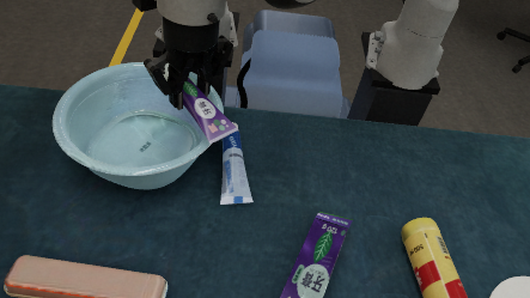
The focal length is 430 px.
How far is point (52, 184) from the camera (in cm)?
67.9
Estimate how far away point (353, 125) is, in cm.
91.5
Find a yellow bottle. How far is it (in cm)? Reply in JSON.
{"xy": [444, 297], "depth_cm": 61.0}
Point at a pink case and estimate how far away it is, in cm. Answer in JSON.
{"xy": [151, 292], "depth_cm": 56.7}
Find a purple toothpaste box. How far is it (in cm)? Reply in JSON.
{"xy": [316, 260], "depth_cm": 63.5}
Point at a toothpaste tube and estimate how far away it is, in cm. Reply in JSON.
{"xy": [198, 105], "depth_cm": 65.9}
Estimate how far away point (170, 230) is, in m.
0.663
